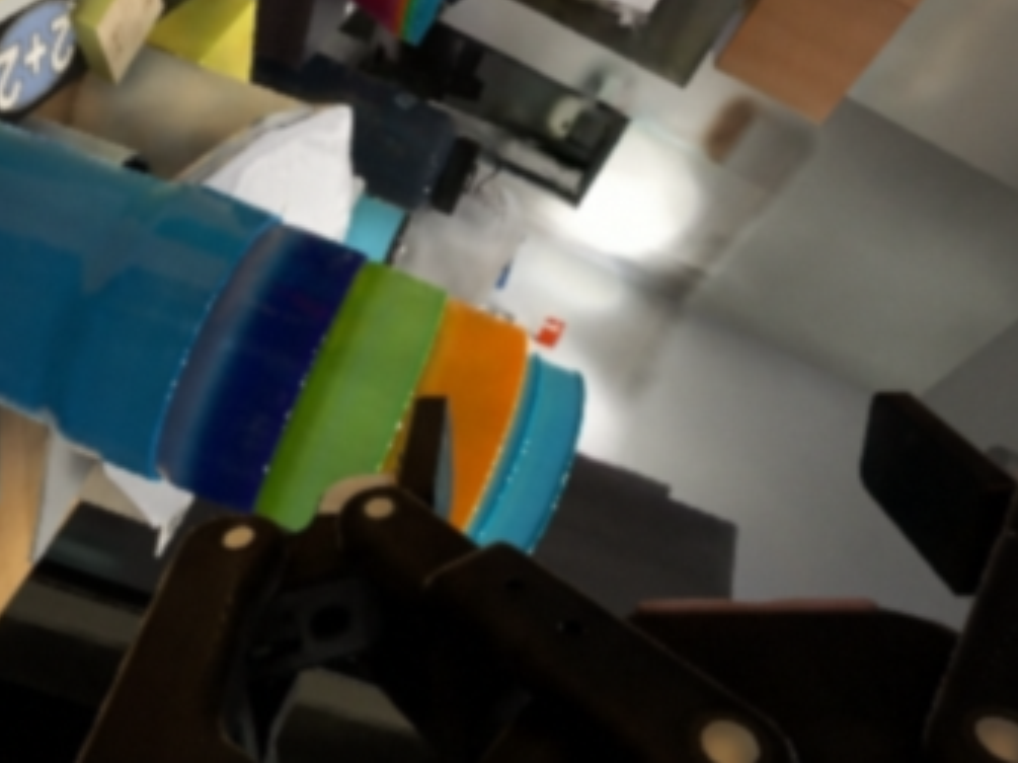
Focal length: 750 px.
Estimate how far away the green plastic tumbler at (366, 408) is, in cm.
19.5
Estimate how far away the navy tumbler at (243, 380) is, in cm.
21.1
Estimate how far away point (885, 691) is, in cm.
7.9
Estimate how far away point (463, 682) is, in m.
0.09
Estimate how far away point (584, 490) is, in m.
1.21
